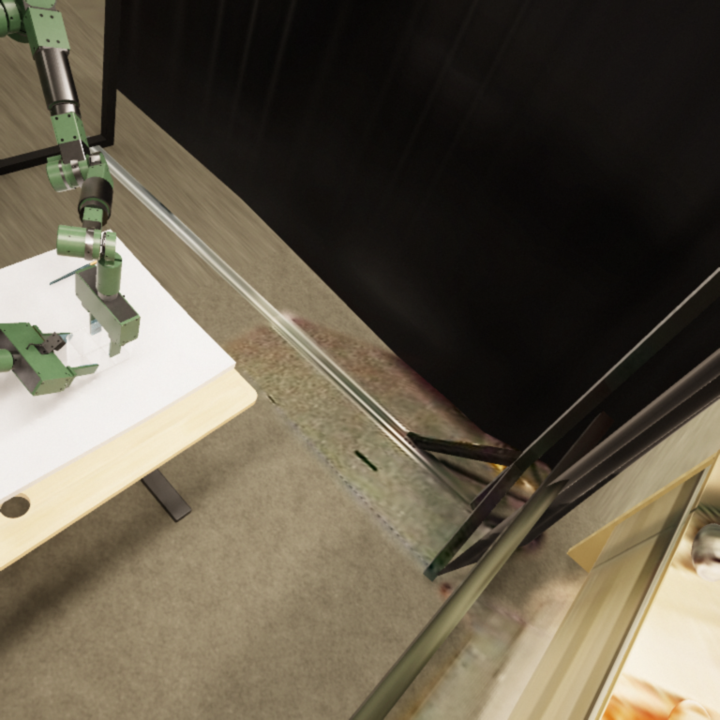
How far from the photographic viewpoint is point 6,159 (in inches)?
101.32

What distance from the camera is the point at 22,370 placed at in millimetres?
1242

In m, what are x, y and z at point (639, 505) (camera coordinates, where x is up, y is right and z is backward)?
(-0.458, 0.879, -2.087)

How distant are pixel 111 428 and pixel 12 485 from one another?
0.209 m

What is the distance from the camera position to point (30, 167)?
8.670 ft

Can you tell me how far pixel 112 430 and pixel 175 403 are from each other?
0.155 m

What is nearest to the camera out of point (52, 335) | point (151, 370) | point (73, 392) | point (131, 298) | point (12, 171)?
point (52, 335)

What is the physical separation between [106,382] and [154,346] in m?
0.143

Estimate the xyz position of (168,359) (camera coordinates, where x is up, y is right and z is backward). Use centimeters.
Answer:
(0.1, -43.8, -151.8)

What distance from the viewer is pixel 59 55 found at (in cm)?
140.0

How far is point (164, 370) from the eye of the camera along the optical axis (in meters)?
1.497

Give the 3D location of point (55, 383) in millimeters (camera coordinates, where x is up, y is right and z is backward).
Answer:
(-45, -578, -1262)

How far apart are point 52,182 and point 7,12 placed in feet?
1.216

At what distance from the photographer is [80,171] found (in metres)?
1.393

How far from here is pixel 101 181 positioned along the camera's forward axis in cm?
131.7

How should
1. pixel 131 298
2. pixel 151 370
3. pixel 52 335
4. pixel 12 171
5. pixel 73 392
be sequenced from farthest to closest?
pixel 12 171 > pixel 131 298 > pixel 151 370 > pixel 73 392 > pixel 52 335

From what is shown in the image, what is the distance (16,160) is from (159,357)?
1.590 metres

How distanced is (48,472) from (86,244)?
45.4cm

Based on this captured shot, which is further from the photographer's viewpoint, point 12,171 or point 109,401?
point 12,171

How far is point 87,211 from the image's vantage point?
1.232 metres

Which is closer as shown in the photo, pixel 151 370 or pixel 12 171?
pixel 151 370

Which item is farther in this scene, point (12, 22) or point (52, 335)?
point (12, 22)

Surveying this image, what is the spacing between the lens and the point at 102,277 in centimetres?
123.1
